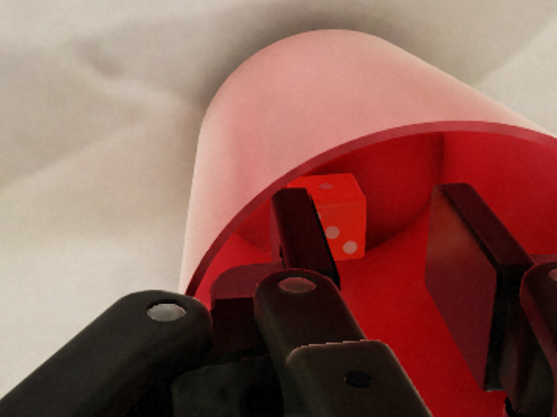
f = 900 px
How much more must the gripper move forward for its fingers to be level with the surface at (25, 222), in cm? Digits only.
3.9

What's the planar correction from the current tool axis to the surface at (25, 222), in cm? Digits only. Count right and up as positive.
(-7.2, -1.5)

